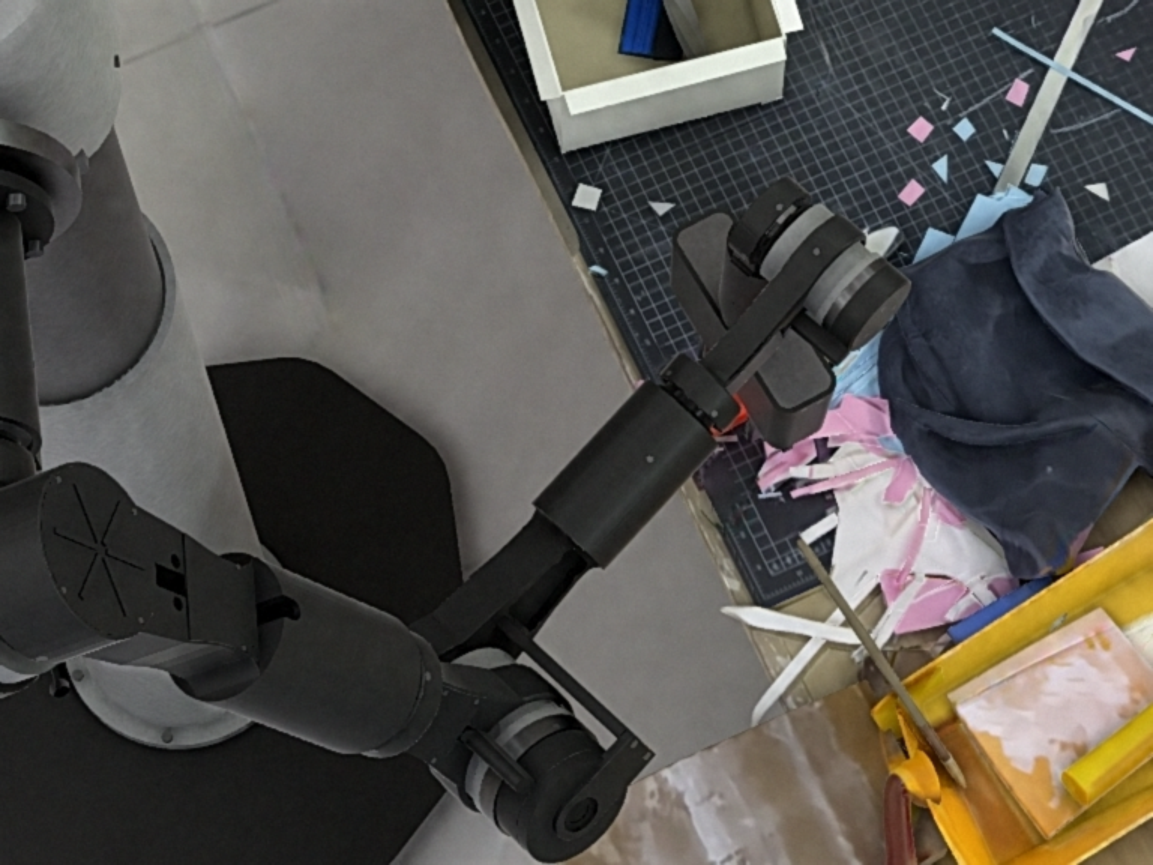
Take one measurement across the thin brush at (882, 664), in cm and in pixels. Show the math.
True span ≈ 19.7 cm
Endpoints: (798, 539), (965, 786)
Apparent span = √((965 - 798)² + (786 - 539)²) = 298 px
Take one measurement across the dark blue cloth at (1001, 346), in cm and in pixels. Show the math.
True span ≈ 20.9 cm
Endpoints: (931, 255), (1116, 495)
Apparent span = √((1116 - 931)² + (495 - 255)²) = 303 px
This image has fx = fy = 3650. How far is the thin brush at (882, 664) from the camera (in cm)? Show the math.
Distance = focal length × true span / apparent span = 3650 × 19.7 / 298 = 241.3 cm
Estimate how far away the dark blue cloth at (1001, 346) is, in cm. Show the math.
Distance = focal length × true span / apparent span = 3650 × 20.9 / 303 = 251.8 cm
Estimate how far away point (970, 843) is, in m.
2.372
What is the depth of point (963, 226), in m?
2.550
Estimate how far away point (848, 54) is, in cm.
260.6
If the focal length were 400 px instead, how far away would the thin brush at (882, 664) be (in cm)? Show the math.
Distance = focal length × true span / apparent span = 400 × 19.7 / 298 = 26.4 cm
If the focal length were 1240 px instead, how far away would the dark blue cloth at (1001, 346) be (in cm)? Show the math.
Distance = focal length × true span / apparent span = 1240 × 20.9 / 303 = 85.5 cm
